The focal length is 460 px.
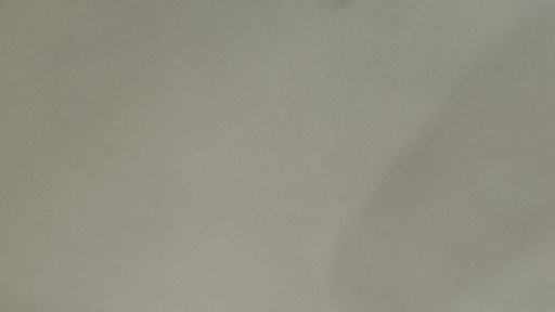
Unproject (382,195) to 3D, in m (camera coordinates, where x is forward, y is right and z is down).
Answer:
(0.226, 0.052, 0.020)

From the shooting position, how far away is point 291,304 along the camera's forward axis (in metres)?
0.23

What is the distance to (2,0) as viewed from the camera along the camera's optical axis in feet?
1.00

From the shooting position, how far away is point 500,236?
0.689 feet

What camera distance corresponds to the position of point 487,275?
0.689 feet

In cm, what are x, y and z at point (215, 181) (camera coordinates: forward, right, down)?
(25.1, -3.4, 1.4)

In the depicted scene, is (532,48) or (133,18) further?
(133,18)

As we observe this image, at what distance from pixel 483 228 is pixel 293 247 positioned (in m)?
0.09

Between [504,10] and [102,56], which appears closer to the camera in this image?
[504,10]

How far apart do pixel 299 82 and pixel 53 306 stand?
0.20 m

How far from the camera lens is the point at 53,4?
293mm

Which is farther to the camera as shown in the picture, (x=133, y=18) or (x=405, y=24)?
(x=133, y=18)

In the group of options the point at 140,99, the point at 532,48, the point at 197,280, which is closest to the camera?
the point at 532,48

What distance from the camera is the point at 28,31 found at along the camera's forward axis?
0.973 feet

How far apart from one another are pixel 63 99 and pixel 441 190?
0.23 meters

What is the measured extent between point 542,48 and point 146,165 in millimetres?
213

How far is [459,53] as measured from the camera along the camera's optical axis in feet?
0.73

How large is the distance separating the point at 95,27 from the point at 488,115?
0.23m

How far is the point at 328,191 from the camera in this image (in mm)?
234

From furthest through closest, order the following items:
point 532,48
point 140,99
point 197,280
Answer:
point 140,99
point 197,280
point 532,48

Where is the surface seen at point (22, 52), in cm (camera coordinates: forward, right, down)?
(29.6, -16.6, -6.7)

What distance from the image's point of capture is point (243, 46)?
0.25 metres

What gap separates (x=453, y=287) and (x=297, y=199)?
0.279ft
